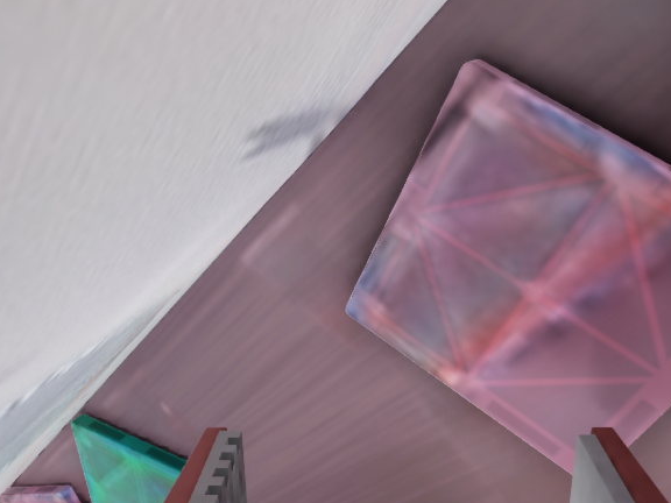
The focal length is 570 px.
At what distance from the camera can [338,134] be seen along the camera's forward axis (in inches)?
5.67

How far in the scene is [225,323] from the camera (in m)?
0.195

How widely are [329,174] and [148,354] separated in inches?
4.63

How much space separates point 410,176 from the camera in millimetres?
131

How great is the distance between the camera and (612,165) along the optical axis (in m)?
0.107

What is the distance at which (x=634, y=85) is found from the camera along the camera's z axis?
105 millimetres

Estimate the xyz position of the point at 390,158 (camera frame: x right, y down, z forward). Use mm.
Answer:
(14, -23, 139)

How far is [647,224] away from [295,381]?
118 millimetres

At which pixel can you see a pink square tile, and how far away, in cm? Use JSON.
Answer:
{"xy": [528, 264], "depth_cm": 12.4}

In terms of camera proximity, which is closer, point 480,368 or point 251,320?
point 480,368

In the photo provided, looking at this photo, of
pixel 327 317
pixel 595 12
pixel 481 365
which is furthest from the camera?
pixel 327 317

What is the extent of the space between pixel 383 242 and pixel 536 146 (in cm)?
4.5

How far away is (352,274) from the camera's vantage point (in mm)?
159

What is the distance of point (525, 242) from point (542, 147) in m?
0.021

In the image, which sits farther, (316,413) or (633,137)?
(316,413)

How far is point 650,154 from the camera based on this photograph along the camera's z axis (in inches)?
4.22

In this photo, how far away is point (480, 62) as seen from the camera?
0.380ft

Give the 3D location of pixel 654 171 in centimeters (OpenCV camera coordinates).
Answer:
(6.0, -1.5, 10.3)
